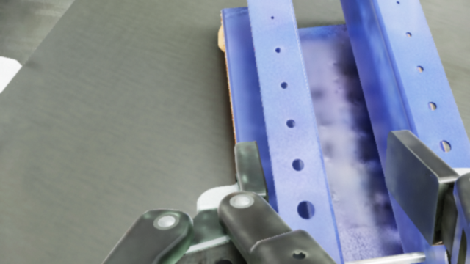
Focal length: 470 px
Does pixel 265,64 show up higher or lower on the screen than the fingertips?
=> In the photo, pixel 265,64 appears higher than the fingertips.
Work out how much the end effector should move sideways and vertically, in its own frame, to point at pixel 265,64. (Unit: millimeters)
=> Move the gripper 9 millimeters to the left and 12 millimeters up.
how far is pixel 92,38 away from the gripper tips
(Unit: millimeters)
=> Looks like 244 millimeters.
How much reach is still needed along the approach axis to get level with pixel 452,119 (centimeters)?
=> Close to 5.8 centimeters.
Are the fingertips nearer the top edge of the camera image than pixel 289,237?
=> Yes.
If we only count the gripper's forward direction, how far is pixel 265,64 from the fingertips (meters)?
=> That'd be 0.089 meters.
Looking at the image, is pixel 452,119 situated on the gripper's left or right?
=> I'm going with right.
